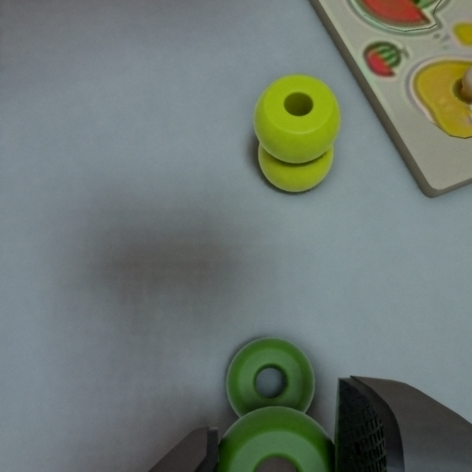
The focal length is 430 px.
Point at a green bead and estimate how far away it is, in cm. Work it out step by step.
Position in the image: (244, 367)
Edges: (226, 379), (313, 373)
Span in the image = √((313 − 226)² + (379 − 373)²) = 87 px
Actual span ≈ 2.9 cm
Depth = focal length × actual span / span in the image = 430 × 2.9 / 87 = 14.3 cm
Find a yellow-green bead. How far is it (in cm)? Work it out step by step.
Position in the image: (296, 104)
Edges: (297, 74), (297, 163)
Span in the image = 163 − 74 = 89 px
Actual span ≈ 3.1 cm
Depth = focal length × actual span / span in the image = 430 × 3.1 / 89 = 15.0 cm
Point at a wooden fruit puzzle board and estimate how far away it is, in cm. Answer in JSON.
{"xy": [421, 149], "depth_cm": 17.9}
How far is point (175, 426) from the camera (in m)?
0.151
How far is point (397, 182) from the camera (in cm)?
18.3
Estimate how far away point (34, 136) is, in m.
0.190
